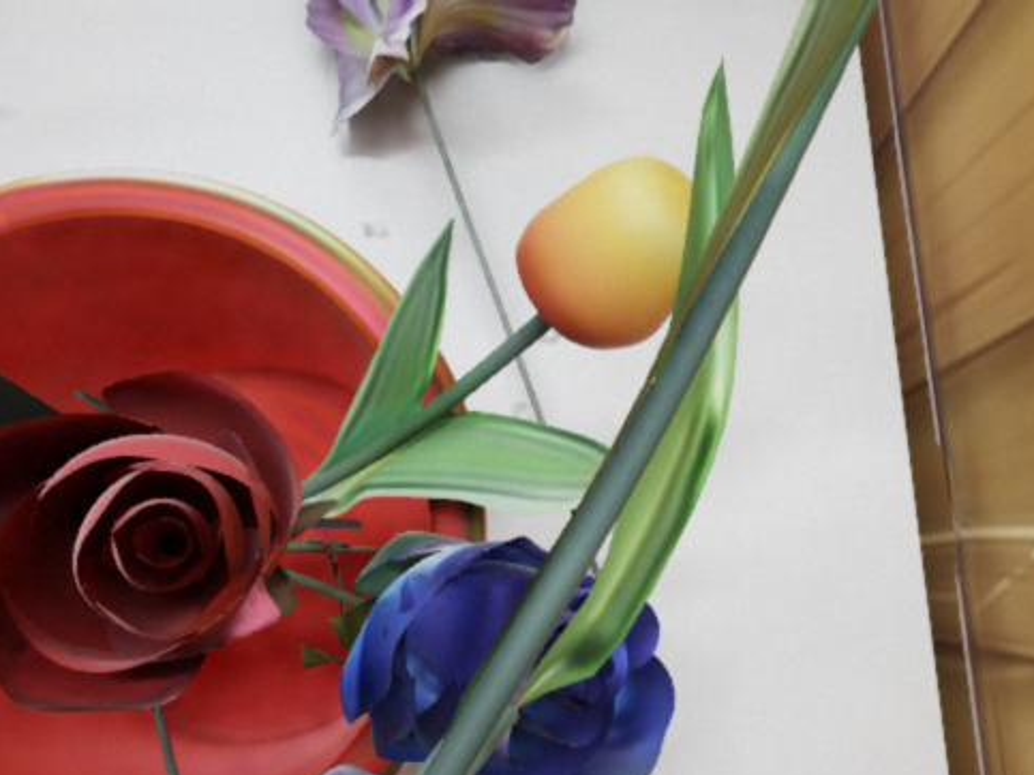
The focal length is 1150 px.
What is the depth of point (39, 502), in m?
0.179
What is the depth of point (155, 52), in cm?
47.7
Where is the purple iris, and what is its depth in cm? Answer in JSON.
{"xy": [367, 56], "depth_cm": 43.8}
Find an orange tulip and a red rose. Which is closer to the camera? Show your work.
Orange tulip: pixel (606, 285), depth ~ 23.3 cm
Red rose: pixel (75, 628), depth ~ 18.8 cm
Depths: 18.8 < 23.3
Closer: red rose
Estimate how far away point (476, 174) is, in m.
0.479
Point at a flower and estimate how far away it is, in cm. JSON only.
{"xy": [686, 414], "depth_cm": 13.0}
